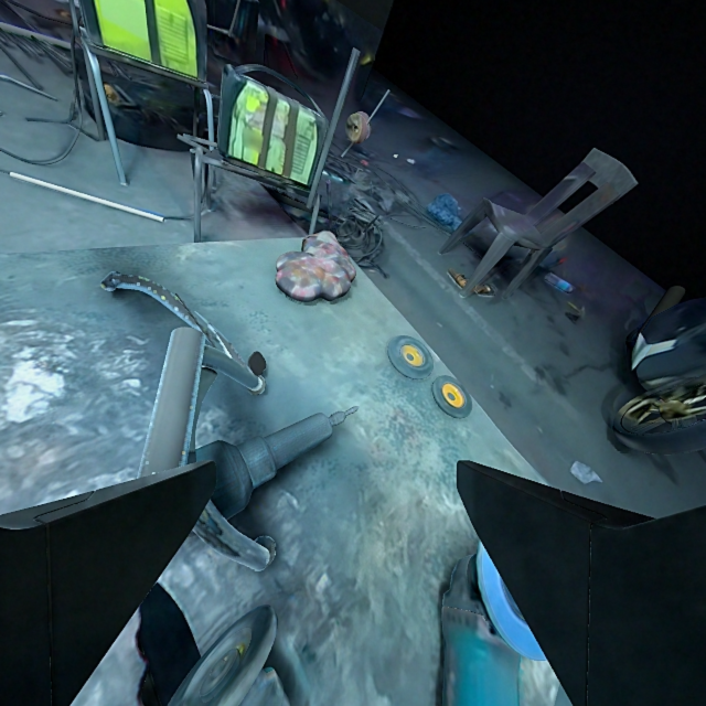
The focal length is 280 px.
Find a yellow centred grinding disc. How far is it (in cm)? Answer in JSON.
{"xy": [420, 363], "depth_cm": 51.1}
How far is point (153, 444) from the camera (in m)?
0.164
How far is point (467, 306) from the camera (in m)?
1.719
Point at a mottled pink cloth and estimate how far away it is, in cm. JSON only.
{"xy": [312, 271], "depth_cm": 48.8}
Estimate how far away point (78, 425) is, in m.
0.276
